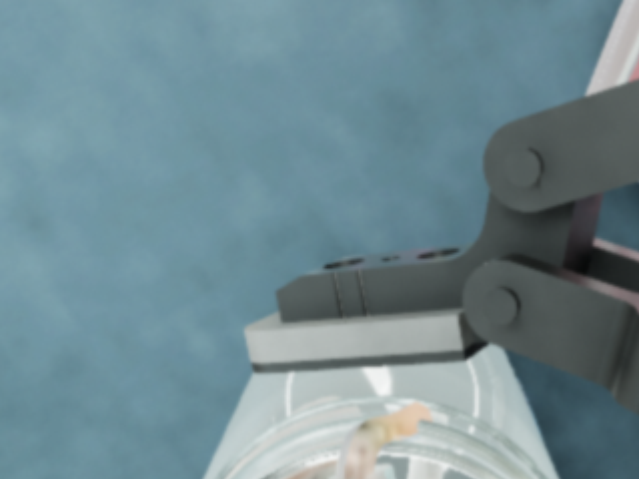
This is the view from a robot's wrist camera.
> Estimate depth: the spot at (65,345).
26.7 centimeters
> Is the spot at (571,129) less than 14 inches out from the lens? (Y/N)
Y
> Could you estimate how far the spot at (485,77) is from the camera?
25.6 centimeters
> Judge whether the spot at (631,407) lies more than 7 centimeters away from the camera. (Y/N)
Y
